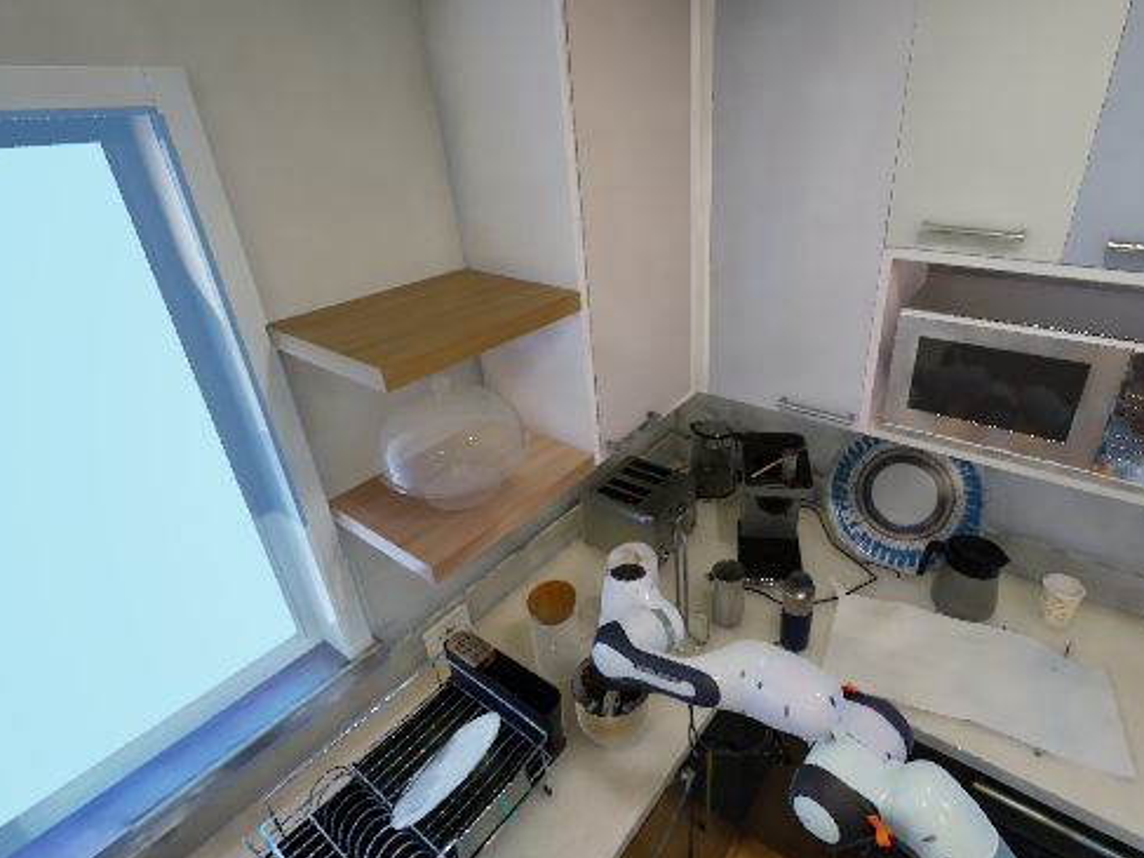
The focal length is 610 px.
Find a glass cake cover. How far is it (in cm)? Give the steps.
Position in the image: (438, 438)
Opposite edges: (378, 433), (523, 433)
Size in pixels = 523 − 378 = 145 px
Real size ≈ 24.6 cm
Distance = focal length × real size ÷ size in pixels = 610 × 24.6 ÷ 145 = 103.5 cm
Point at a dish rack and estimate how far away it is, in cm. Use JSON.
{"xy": [346, 849], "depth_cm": 106.7}
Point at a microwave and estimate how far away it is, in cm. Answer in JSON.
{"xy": [1037, 379], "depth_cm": 116.1}
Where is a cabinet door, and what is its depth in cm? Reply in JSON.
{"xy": [616, 57], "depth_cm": 107.0}
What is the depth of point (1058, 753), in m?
1.230
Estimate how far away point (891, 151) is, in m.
1.140
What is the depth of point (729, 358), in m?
1.529
